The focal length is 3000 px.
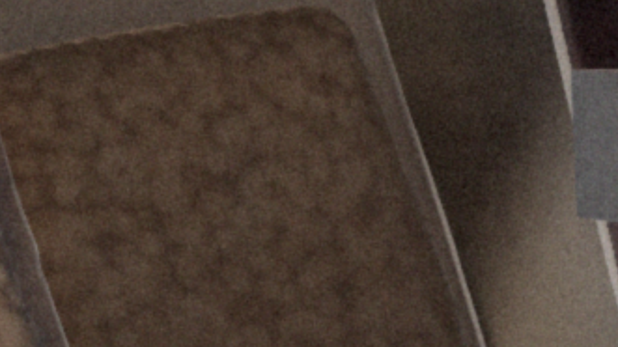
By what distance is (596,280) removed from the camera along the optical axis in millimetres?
542

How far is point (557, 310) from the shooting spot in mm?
536

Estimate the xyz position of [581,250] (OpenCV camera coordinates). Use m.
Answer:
(0.049, 0.014, 0.543)

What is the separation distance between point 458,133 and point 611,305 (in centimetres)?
4.2

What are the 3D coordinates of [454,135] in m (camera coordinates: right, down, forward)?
(0.026, -0.007, 0.538)

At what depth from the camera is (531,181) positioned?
54.2cm

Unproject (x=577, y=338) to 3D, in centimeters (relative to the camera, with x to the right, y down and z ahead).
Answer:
(4.8, 3.0, 53.6)

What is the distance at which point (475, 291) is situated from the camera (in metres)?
0.530

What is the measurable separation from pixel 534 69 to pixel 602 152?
0.072 m

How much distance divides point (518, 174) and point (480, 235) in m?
0.015

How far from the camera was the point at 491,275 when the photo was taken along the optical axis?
532 millimetres

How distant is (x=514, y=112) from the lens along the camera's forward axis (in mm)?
545

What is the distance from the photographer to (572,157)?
0.548 m

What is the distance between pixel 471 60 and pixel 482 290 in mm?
44

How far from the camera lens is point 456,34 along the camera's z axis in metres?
0.545

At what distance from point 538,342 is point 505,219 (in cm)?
2.3

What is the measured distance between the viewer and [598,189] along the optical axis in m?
0.482
